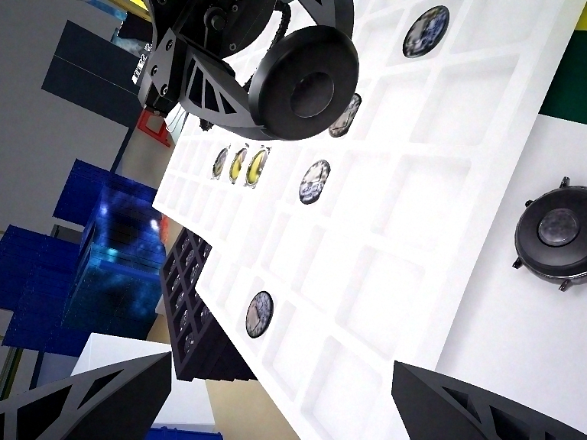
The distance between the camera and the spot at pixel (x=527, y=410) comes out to 8.2 centimetres.
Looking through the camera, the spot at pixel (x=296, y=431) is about 31.8 centimetres away.
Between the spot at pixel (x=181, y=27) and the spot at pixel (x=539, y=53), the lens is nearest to the spot at pixel (x=181, y=27).
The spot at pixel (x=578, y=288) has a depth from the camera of 21.6 centimetres.
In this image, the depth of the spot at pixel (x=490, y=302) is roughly 25.3 centimetres.
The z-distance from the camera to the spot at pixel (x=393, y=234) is 31.9 centimetres.
